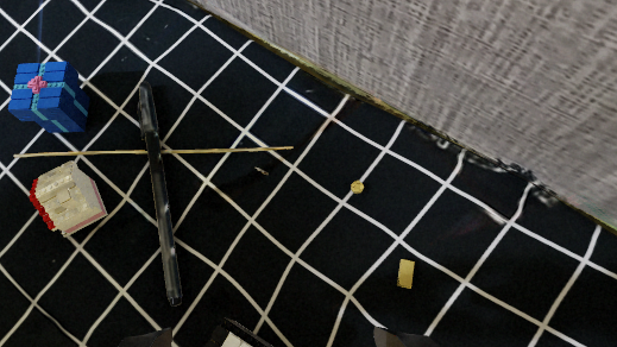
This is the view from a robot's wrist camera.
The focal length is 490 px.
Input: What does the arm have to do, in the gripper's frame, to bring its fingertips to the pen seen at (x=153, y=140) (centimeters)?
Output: left 7.6, then up 9.3, then forward 10.1
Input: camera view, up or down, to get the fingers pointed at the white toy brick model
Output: up
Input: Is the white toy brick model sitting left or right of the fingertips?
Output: left
